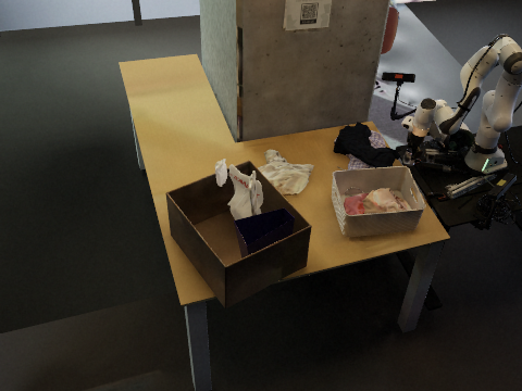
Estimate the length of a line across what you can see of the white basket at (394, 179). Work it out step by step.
True size: about 41.5 cm
Edge pixels: (332, 205), (421, 196)
Size in the image = sqrt((421 - 332)^2 + (205 - 196)^2) = 89 px
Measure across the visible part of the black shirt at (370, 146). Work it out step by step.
True size: about 33.8 cm
Edge pixels: (339, 134), (400, 157)
Size in the image = sqrt((400 - 339)^2 + (157 - 134)^2) = 65 px
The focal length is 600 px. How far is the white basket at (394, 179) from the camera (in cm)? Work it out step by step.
Depth = focal length * true size / size in the image = 600 * 41.5 / 89 = 279.8 cm
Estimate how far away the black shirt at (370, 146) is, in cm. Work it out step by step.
Depth = focal length * true size / size in the image = 600 * 33.8 / 65 = 312.0 cm
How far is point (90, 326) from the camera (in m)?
3.160
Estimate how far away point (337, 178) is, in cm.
286.0
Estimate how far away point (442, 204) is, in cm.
299.6
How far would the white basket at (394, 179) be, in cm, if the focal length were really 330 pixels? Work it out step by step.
Depth = focal length * true size / size in the image = 330 * 41.5 / 89 = 153.9 cm
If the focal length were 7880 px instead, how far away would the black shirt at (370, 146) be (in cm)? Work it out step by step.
Depth = focal length * true size / size in the image = 7880 * 33.8 / 65 = 4097.6 cm
